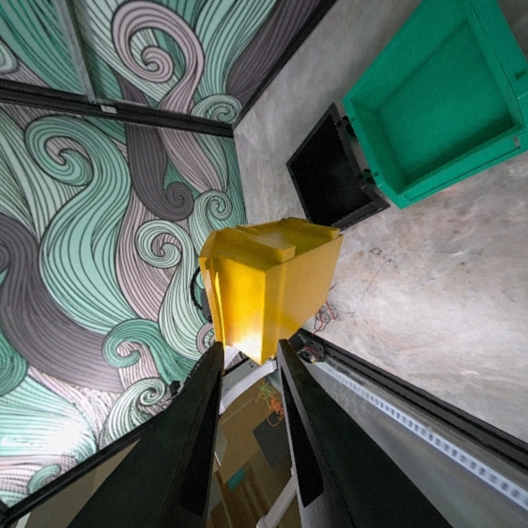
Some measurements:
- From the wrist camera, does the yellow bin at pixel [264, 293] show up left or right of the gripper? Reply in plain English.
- Right, I think.
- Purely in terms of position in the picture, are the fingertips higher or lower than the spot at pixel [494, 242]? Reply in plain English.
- In the picture, the fingertips appear lower than the spot at pixel [494, 242].
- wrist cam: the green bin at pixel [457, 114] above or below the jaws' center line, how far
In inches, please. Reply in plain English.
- Looks like 6.1 inches up.
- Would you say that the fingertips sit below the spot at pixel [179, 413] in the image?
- No.
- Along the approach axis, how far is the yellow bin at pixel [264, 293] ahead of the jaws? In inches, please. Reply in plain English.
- The yellow bin at pixel [264, 293] is 1.1 inches ahead.
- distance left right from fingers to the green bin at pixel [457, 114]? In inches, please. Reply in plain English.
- 10.7 inches to the right or so.
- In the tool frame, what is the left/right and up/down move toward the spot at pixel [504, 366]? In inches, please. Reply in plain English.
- To center the spot at pixel [504, 366] on the tool axis, the gripper moves 14.7 inches to the right and 5.9 inches down.
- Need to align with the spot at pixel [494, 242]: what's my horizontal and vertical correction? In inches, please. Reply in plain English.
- Move 12.9 inches to the right and 0.6 inches up to align with the spot at pixel [494, 242].
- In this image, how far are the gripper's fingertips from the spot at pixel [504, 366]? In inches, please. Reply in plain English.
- 16.0 inches, roughly.
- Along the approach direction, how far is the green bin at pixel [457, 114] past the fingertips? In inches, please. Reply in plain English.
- The green bin at pixel [457, 114] is 8.5 inches ahead.
